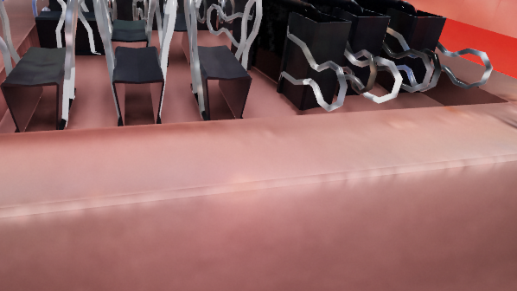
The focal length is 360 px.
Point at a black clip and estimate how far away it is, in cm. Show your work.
Location: (305, 82)
Endpoints: (317, 107), (332, 16)
Size in the image = √((332 − 317)² + (107 − 16)²) = 92 px
Physical size ≈ 3.3 cm
Distance from the camera = focal length × physical size / size in the image = 360 × 3.3 / 92 = 12.9 cm
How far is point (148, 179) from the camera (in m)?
0.07
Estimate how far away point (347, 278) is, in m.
0.10
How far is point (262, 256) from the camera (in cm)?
8.5
